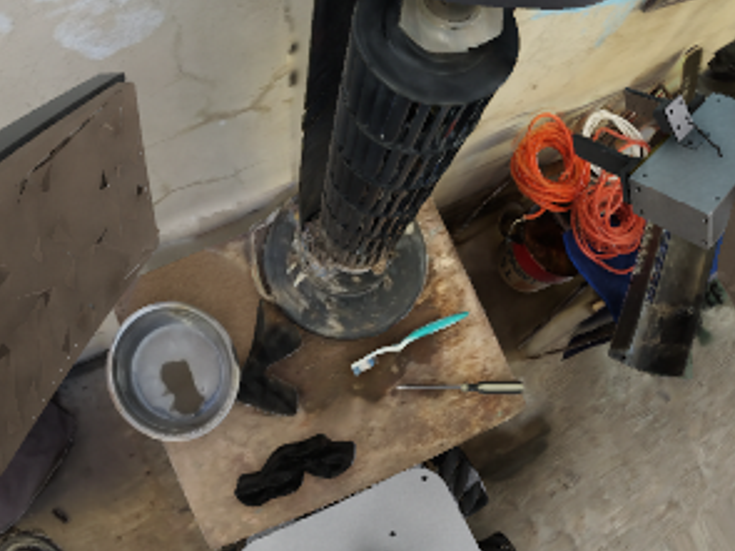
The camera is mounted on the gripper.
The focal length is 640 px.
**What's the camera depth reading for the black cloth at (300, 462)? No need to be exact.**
The black cloth at (300, 462) is at a depth of 85 centimeters.

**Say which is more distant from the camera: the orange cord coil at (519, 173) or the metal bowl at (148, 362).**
Between the orange cord coil at (519, 173) and the metal bowl at (148, 362), the greater distance from the camera belongs to the orange cord coil.

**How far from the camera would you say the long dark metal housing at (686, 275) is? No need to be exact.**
The camera sees the long dark metal housing at (686, 275) at a depth of 110 centimeters.

